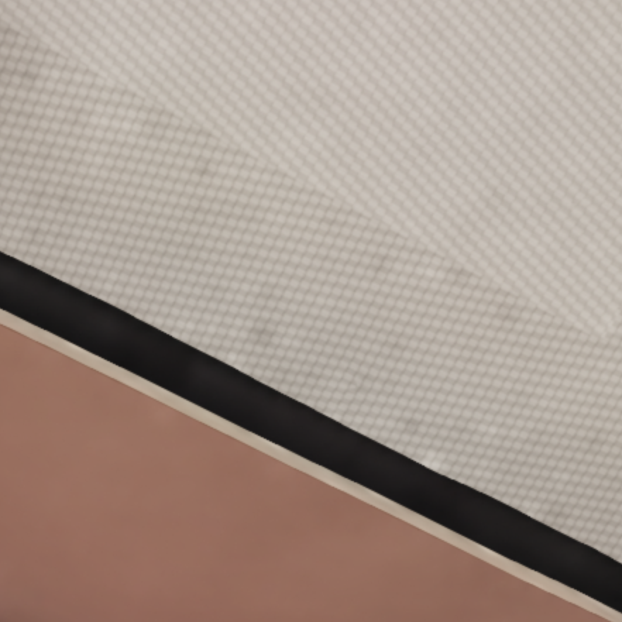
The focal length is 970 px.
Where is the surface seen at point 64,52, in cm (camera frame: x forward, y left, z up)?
(19.5, 4.9, 5.1)

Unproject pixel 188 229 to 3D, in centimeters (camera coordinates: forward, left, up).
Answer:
(20.2, 2.6, 1.7)

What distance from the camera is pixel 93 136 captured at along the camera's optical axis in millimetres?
197

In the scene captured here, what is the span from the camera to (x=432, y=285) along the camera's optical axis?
0.685 ft

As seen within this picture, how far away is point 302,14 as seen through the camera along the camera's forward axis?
7.84 inches

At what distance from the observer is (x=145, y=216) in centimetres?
20.0

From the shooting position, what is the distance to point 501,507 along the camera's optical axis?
0.219m

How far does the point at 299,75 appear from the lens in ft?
0.658

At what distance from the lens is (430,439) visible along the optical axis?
8.39 inches

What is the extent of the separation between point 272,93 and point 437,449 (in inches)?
3.24

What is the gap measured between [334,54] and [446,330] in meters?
0.061

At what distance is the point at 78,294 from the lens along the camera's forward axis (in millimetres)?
202

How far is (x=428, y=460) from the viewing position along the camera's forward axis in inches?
8.41

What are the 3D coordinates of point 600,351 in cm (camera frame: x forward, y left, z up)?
(21.5, -6.0, -0.9)
